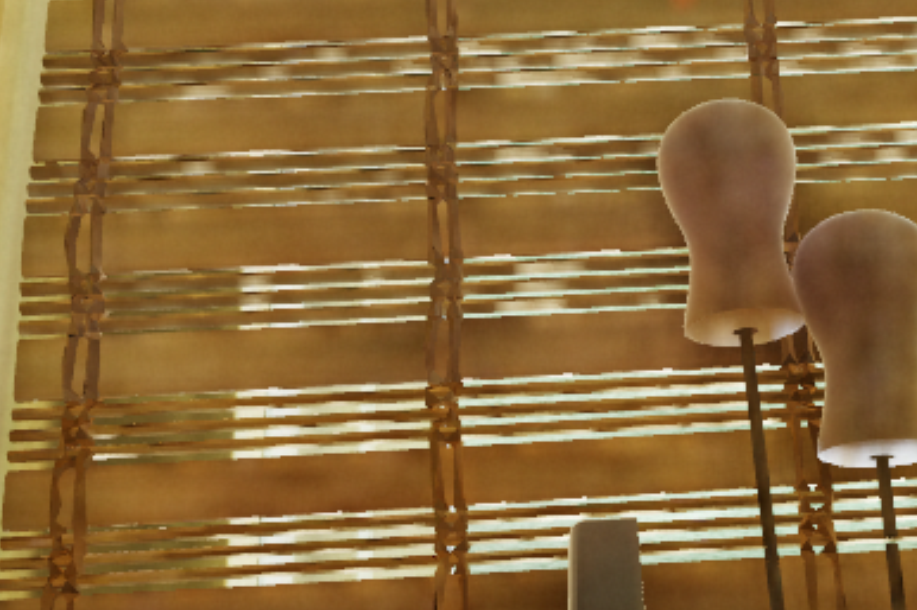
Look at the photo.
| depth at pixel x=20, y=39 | 21.7 centimetres |
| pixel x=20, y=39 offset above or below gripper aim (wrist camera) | Up 5.9 centimetres |
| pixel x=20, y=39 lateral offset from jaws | Left 11.6 centimetres |
